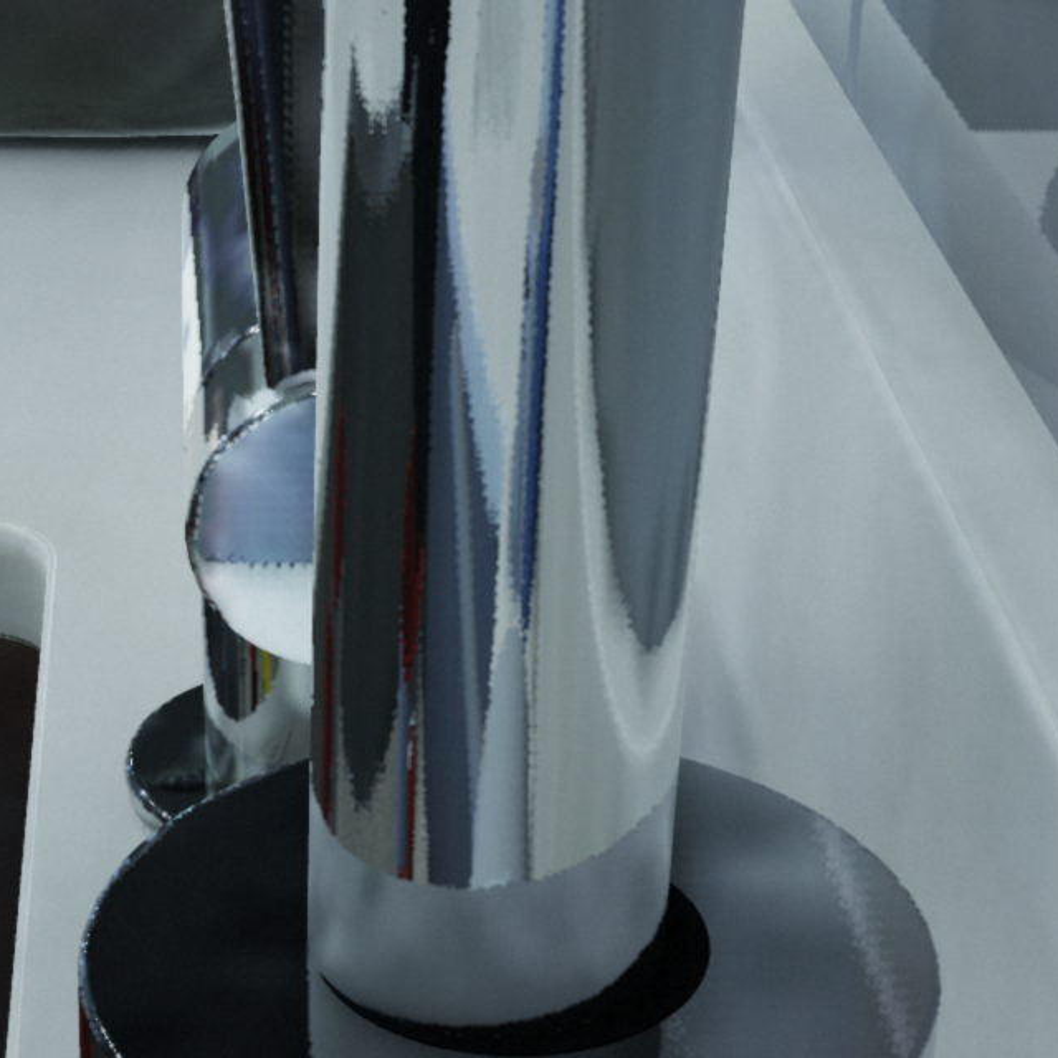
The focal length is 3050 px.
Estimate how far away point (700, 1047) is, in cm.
18.3
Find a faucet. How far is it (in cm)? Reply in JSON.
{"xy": [543, 551], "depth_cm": 16.7}
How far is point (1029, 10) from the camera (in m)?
0.285
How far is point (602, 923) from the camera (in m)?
0.182
